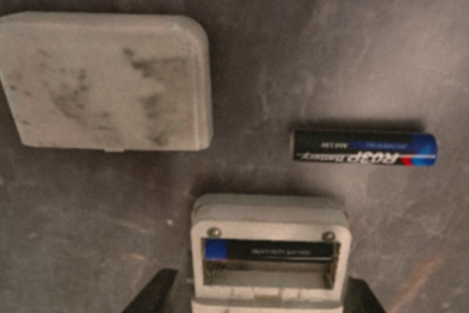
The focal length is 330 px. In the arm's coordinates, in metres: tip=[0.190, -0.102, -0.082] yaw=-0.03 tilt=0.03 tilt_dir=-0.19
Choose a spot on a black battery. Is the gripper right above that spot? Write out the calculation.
Black battery: pixel (263, 253)
Spot straight below the gripper: (264, 258)
Offset right in the picture ≈ 0.000 m
Offset up in the picture ≈ 0.002 m
Picture right, in the arm's axes = (cos(yaw), sin(yaw)) = (cos(-0.03), sin(-0.03)) = (1.000, -0.030)
Picture up, in the arm's axes = (-sin(yaw), cos(yaw)) = (0.030, 1.000)
Move = offset right × picture right + offset up × picture up = 0.000 × (1.000, -0.030) + 0.002 × (0.030, 1.000) = (0.000, 0.002) m
Target = tip + move = (0.190, -0.102) + (0.000, 0.002) = (0.190, -0.100) m
Length of the move = √(0.000² + 0.002²) = 0.002 m
Lined up (within 0.02 m)? 0.002 < 0.02, so yes
